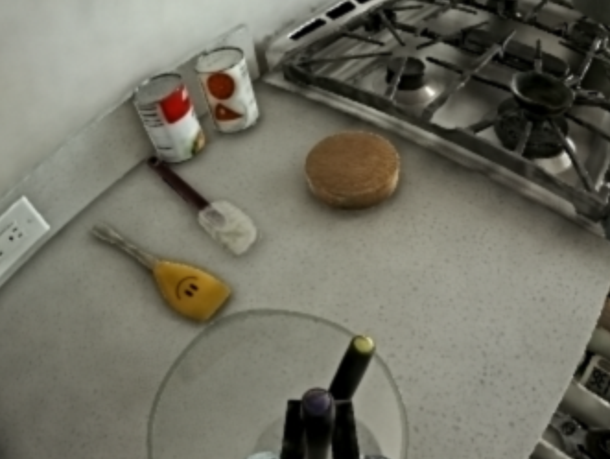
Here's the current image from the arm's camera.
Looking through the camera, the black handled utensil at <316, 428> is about 0.13 m away.
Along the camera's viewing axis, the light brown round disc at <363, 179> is 0.48 m out.
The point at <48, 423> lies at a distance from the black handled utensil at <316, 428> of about 0.40 m.
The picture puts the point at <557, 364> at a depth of 0.34 m.
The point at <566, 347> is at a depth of 0.35 m.
